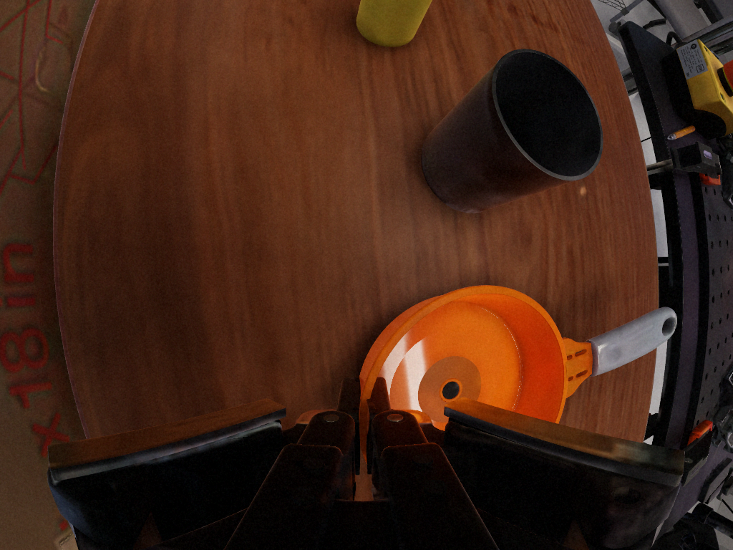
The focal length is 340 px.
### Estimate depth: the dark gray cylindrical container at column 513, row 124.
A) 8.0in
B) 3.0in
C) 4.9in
C)

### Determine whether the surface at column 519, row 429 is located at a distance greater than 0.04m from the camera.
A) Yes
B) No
A)

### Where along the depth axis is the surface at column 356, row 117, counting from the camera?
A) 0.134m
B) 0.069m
A)

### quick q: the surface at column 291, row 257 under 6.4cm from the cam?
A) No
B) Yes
A)

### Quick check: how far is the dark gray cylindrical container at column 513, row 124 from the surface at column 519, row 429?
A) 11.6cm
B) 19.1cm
A)

